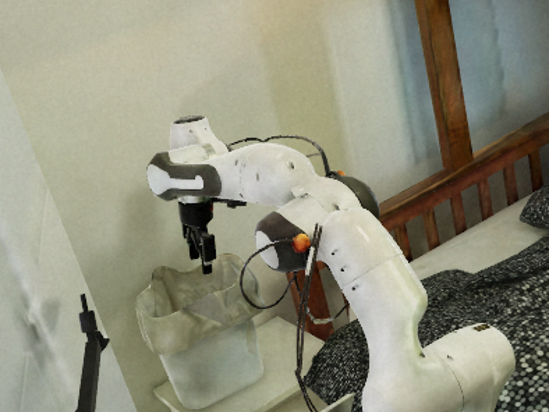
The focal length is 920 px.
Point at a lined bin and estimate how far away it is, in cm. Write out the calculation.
Position in the image: (223, 338)
Endpoints: (180, 270), (234, 392)
Span in the image = sqrt((234 - 180)^2 + (392 - 270)^2) = 133 px
Real span: about 32.4 cm
Distance from the camera = focal length * real span / span in the image = 920 * 32.4 / 133 = 224.1 cm
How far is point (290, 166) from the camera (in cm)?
153.1
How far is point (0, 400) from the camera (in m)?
1.842
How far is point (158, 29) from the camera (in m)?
2.106
